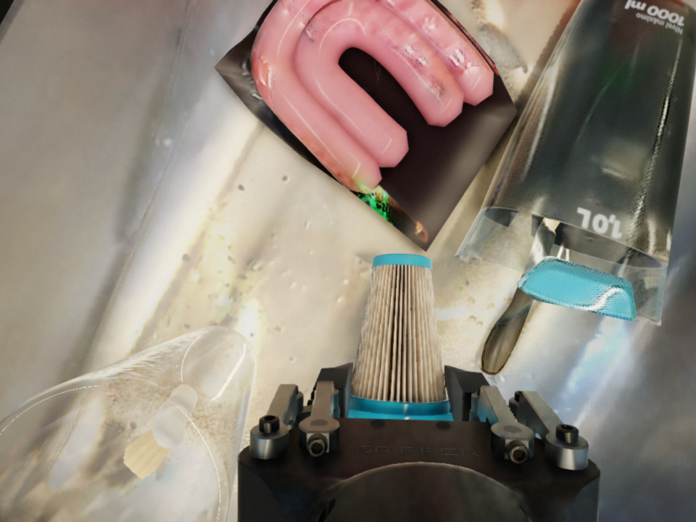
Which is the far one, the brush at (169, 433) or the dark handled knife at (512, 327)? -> the dark handled knife
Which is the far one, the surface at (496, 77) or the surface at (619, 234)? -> the surface at (496, 77)
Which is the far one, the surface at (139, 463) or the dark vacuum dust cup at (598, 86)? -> the dark vacuum dust cup at (598, 86)
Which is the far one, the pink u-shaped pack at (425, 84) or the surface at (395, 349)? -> the pink u-shaped pack at (425, 84)
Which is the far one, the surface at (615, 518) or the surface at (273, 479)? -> the surface at (615, 518)
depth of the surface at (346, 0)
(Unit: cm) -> about 25.4 centimetres
